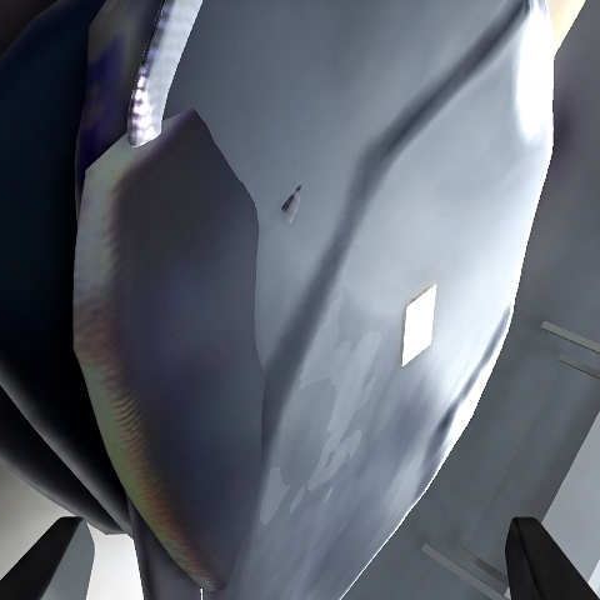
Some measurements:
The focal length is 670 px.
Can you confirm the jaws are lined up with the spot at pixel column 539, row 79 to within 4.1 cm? no
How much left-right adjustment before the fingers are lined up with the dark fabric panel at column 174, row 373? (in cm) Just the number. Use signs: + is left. 3.7
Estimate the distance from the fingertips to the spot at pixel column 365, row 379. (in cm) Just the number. 13.6
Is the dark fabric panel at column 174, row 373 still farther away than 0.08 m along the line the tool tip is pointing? no
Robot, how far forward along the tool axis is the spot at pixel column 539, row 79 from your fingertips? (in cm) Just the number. 18.8
